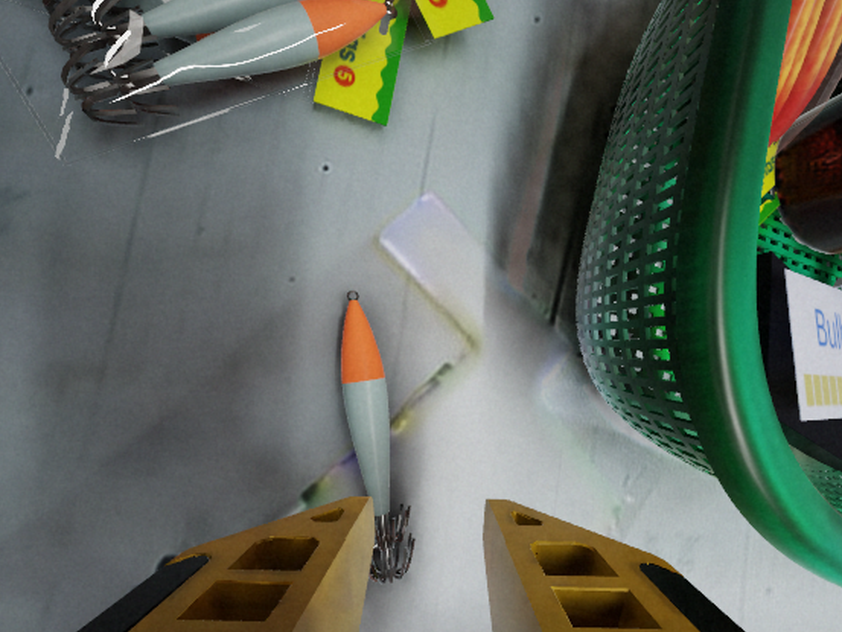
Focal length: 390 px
Figure out the distance from the fingertips to the green plastic basket located at [723, 218]. Use a full sentence.

The green plastic basket located at [723, 218] lies roughly 9.4 centimeters from the fingertips.

Do you know how far the fingertips are from the spot at pixel [373, 235]? Use a full sentence.

The spot at pixel [373, 235] is located 11.5 centimeters from the end effector's fingertips.

Checking alignment with the spot at pixel [727, 136]: does the arm go left or right? Use a full sentence.

Relative to the gripper, the spot at pixel [727, 136] is on the right.

How far does the TCP still need to travel forward to reach the level of the spot at pixel [727, 136]? Use a full sentence.

To be level with the spot at pixel [727, 136], the gripper must still advance 2.8 centimeters.

wrist cam says up or down from the gripper's centerline for the spot at pixel [727, 136]? Use a full sentence.

From the wrist cam's viewpoint, getting the tool on the spot at pixel [727, 136] means going up.

